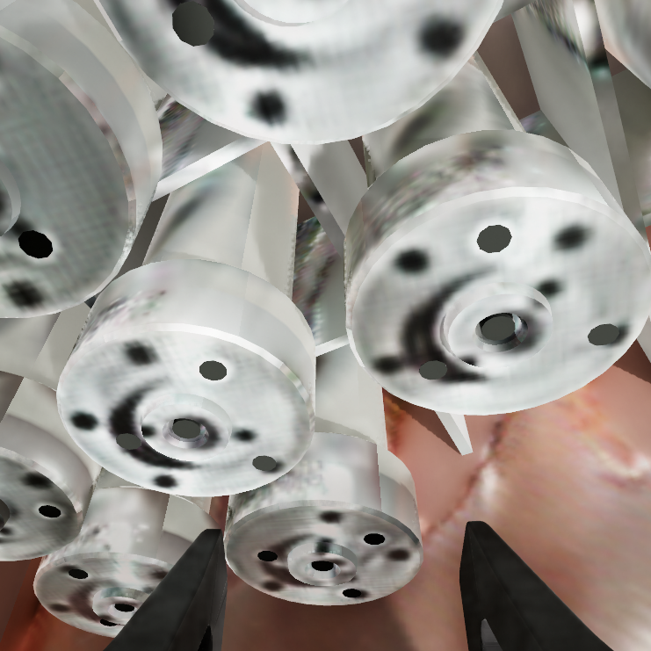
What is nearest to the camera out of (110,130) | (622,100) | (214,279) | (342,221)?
(110,130)

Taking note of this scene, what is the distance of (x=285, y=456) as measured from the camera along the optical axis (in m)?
0.092

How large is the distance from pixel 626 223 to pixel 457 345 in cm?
2.2

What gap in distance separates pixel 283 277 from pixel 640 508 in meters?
0.081

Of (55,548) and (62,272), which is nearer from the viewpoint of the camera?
(62,272)

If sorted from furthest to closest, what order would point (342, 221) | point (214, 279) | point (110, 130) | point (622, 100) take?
point (622, 100) > point (342, 221) > point (214, 279) > point (110, 130)

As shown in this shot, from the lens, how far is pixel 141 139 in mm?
68

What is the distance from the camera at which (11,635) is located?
178mm

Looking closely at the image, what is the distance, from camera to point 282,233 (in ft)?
0.373

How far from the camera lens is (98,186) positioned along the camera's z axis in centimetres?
6.4

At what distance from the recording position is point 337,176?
0.121 m

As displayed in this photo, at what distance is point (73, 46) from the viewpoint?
0.061 meters

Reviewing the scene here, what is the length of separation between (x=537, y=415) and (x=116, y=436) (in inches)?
3.75

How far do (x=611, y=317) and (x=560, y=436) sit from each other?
0.071 meters

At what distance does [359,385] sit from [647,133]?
0.074 m

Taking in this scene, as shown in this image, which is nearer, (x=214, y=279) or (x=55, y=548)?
(x=214, y=279)

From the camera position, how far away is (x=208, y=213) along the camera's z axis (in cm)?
10.6

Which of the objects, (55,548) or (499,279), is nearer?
(499,279)

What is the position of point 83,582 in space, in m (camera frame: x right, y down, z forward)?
(-0.046, 0.049, 0.119)

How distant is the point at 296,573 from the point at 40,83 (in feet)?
0.289

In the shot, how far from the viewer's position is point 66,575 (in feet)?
0.387

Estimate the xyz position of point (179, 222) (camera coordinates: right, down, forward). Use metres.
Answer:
(-0.025, -0.017, 0.106)

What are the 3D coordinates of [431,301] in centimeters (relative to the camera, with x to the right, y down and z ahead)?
(1.2, -0.3, 7.2)
